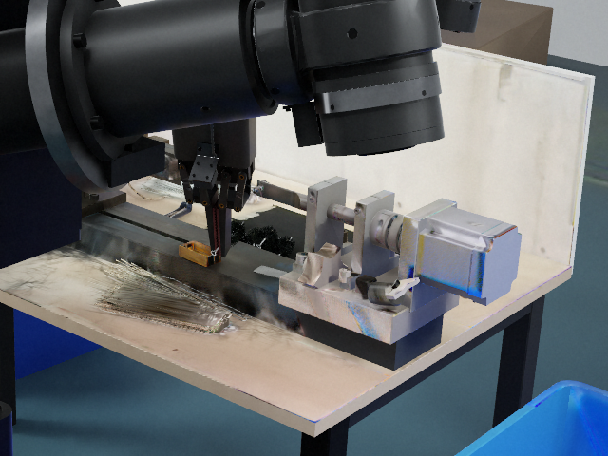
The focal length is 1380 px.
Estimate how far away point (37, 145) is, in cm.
100.8
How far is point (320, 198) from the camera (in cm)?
163.8
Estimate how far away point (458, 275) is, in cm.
152.6
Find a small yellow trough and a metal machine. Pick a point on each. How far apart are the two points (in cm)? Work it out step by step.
Small yellow trough: at (204, 258), depth ~ 174.6 cm
Metal machine: at (383, 322), depth ~ 156.2 cm
Difference across the image ~ 22.6 cm
Depth difference = 174.6 - 156.2 = 18.4 cm
Distance = sqrt(difference across the image**2 + depth difference**2) = sqrt(22.6**2 + 18.4**2) = 29.1 cm
